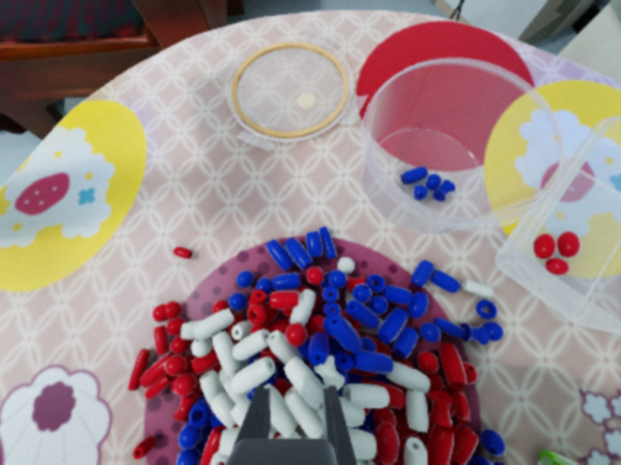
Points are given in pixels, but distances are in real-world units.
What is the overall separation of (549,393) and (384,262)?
170mm

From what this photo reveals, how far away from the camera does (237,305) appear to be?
214mm

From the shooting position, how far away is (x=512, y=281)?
0.232 metres

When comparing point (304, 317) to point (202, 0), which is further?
point (202, 0)

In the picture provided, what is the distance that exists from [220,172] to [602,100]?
44.5cm

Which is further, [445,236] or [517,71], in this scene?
[517,71]

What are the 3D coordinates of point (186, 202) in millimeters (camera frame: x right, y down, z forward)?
(-135, -33, 261)

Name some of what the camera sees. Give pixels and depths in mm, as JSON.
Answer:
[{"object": "round tub lid", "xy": [284, 85], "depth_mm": 297}, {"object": "clear round tub", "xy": [503, 183], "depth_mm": 233}]

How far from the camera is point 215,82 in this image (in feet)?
0.995

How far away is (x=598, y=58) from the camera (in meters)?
0.575

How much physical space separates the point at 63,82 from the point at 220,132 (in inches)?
32.21

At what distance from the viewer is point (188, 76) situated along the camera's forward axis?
30.7 centimetres

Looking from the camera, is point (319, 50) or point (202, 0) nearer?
point (319, 50)

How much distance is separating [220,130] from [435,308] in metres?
0.301

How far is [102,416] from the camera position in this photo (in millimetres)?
210

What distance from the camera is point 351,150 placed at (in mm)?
273

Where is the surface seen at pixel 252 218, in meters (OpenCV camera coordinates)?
(-0.062, -0.015, 0.254)

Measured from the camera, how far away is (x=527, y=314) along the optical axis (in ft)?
0.736
